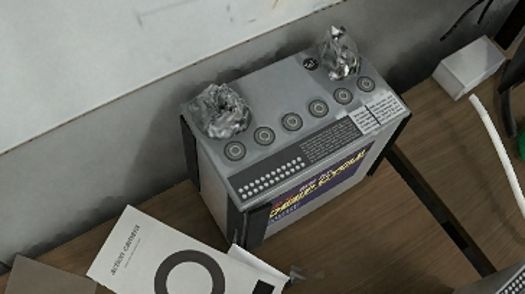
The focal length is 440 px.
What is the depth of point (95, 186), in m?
0.563
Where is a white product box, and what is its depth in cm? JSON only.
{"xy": [147, 263], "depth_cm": 51.6}
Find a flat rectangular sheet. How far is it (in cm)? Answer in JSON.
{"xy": [45, 281], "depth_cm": 53.2}
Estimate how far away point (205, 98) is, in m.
0.462
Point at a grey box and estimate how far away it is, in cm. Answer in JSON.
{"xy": [310, 137], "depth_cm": 47.1}
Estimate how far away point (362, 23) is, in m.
0.655
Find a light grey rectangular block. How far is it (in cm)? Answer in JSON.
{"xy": [468, 62], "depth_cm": 77.1}
